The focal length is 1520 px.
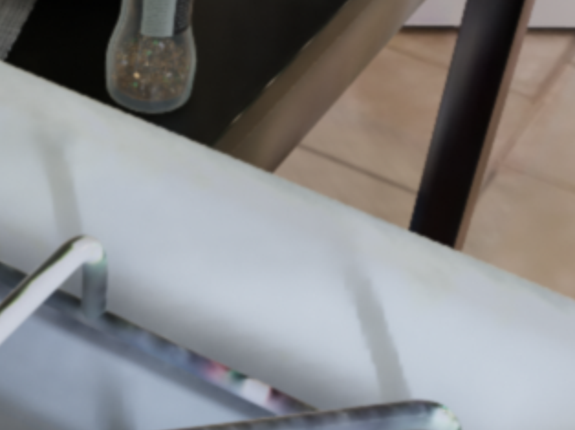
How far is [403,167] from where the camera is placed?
204.2 cm

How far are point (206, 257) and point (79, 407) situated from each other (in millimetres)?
55

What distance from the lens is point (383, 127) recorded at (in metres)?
2.110

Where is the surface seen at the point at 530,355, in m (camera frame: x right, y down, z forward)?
(0.063, 0.036, 0.395)

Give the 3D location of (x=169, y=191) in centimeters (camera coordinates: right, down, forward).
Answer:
(-3.3, -0.7, 42.6)

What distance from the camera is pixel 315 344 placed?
39.9 centimetres

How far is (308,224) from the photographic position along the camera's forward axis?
16.59 inches

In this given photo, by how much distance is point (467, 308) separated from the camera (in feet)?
1.324

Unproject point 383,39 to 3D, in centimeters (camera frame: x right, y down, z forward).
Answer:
(6.6, -12.0, 105.0)

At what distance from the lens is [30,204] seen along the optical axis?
426mm

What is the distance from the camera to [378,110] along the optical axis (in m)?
2.141

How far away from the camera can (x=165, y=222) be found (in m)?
0.421

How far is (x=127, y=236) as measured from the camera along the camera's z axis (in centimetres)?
41.9
